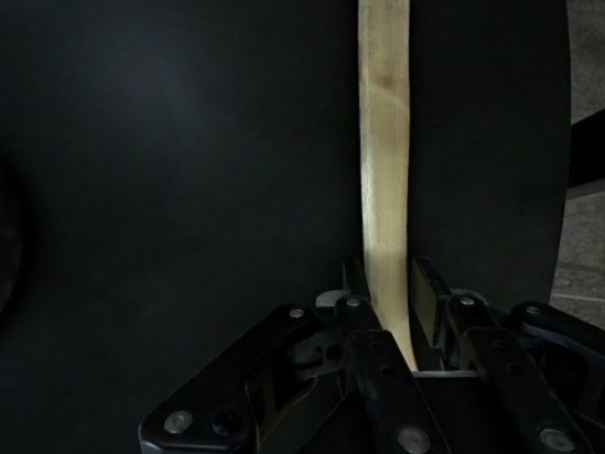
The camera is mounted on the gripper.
How far does the camera sit from the spot at pixel (538, 269)? Answer: 18.1 cm
How far would I have to move to get from the spot at pixel (336, 34) to the spot at pixel (247, 46) in a straight line? Answer: 4.4 cm
So which is further, the spot at pixel (547, 420) or the spot at pixel (454, 168)? Answer: The spot at pixel (454, 168)
Of the spot at pixel (574, 293) and the spot at pixel (336, 34), which lies nearer to the camera? Answer: The spot at pixel (336, 34)
